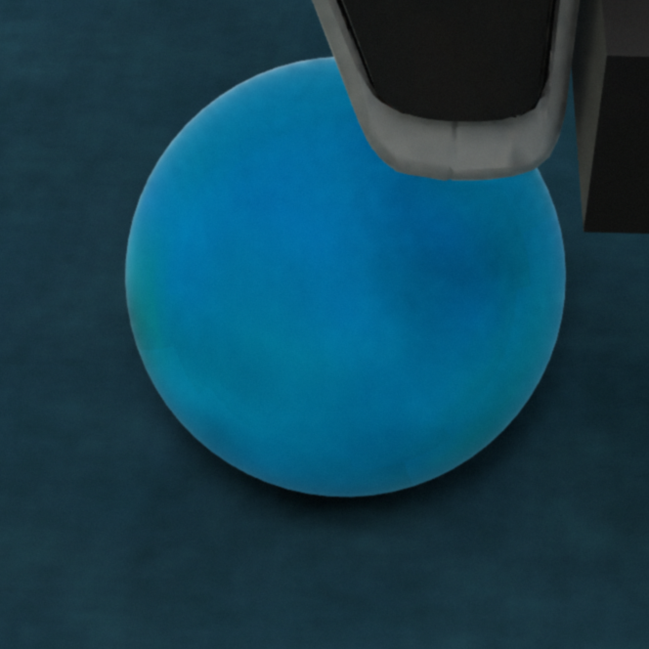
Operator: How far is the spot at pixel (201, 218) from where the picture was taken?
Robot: I'd estimate 35.3 cm.
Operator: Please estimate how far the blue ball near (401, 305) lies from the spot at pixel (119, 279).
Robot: approx 8.8 cm
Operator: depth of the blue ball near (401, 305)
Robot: 34.6 cm.
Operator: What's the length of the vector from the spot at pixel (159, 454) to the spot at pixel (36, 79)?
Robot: Best guess: 9.4 cm.
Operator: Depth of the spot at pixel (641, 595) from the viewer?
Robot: The depth is 37.2 cm.
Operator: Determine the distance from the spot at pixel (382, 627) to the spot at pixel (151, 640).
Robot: About 3.4 cm apart.
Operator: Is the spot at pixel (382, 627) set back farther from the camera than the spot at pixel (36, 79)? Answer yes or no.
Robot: No.
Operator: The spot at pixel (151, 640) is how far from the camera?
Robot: It's roughly 36.9 cm from the lens.
